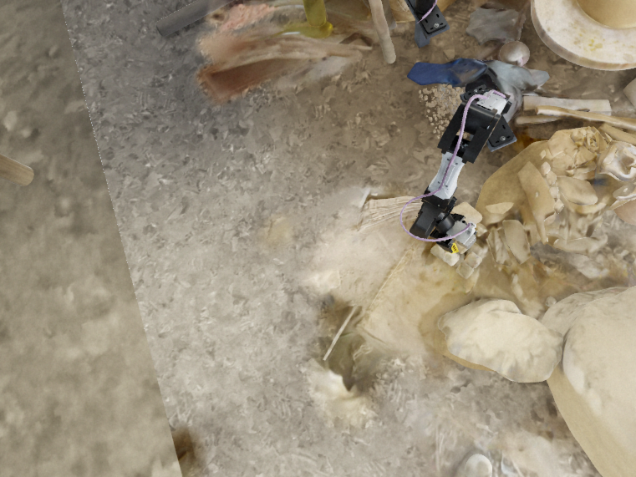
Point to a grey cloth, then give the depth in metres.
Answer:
(502, 73), 1.412 metres

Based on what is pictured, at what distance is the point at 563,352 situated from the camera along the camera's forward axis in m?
1.058

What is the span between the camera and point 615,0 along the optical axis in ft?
3.750

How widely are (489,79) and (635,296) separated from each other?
842mm

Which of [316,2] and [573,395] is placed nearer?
[573,395]

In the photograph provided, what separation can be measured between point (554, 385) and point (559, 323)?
0.556 feet

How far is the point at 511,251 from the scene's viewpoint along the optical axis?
1274 mm

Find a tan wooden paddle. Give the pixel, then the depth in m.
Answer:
(552, 110), 1.289 m

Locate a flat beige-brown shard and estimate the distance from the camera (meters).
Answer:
(516,230), 1.263 meters

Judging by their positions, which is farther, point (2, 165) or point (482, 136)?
point (2, 165)

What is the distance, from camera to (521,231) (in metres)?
1.260

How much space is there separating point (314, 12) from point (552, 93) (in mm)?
902

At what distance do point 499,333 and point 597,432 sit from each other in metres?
0.298

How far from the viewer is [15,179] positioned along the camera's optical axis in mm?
1702

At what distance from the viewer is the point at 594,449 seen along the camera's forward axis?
1033 millimetres

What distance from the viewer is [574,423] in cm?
109.4

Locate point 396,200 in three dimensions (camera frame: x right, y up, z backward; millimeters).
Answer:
(276, 131, -1428)

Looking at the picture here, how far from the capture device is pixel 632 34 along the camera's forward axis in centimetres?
121.4

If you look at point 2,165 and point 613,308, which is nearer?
point 613,308

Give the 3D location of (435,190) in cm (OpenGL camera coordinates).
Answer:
(30.7, 12.5, -106.9)
